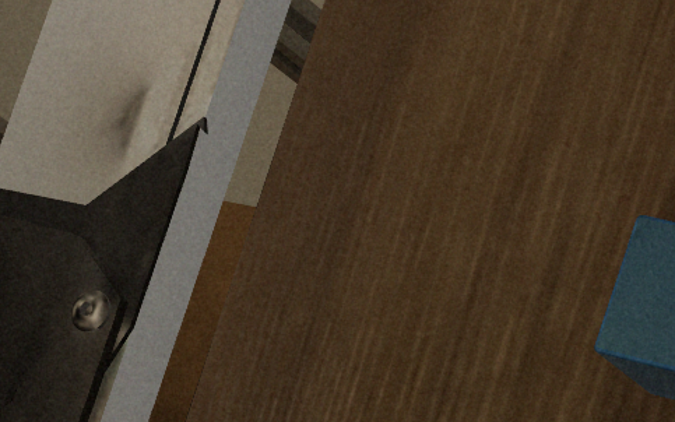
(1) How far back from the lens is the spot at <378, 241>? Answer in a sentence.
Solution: The spot at <378, 241> is at a depth of 73.9 cm.
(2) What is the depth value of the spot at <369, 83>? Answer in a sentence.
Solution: The distance from the camera to the spot at <369, 83> comes out to 75.5 cm.
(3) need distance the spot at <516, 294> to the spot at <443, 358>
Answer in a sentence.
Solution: The vector from the spot at <516, 294> to the spot at <443, 358> has a length of 2.3 cm.
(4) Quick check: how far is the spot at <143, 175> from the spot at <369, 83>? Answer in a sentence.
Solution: The straight-line distance between the spot at <143, 175> and the spot at <369, 83> is 7.2 cm.
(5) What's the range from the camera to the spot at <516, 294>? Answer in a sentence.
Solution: In camera coordinates, the spot at <516, 294> has a depth of 71.6 cm.
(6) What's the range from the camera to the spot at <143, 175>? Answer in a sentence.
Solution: Judging by eye, the spot at <143, 175> is 79.1 cm from the camera.
